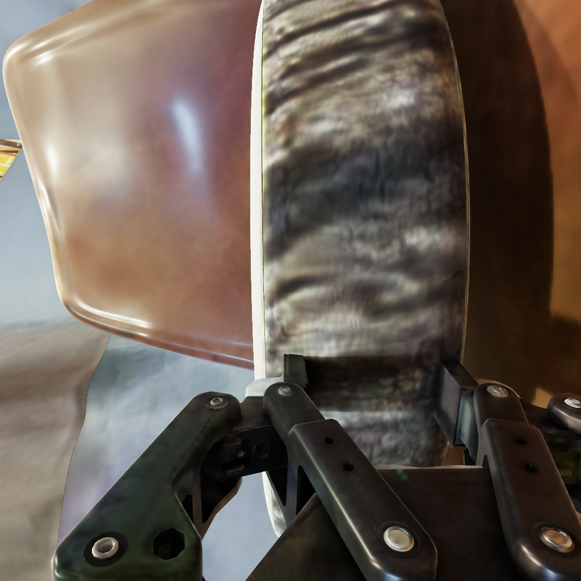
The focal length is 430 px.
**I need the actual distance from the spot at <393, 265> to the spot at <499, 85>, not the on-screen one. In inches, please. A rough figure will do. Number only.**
4

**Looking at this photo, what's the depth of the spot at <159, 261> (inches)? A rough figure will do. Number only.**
23

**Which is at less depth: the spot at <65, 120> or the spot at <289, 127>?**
spot at <289, 127>

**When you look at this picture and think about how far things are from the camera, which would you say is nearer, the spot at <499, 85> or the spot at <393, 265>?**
spot at <393, 265>

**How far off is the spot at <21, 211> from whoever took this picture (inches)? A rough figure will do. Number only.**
54

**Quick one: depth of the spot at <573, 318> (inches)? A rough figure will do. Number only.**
6

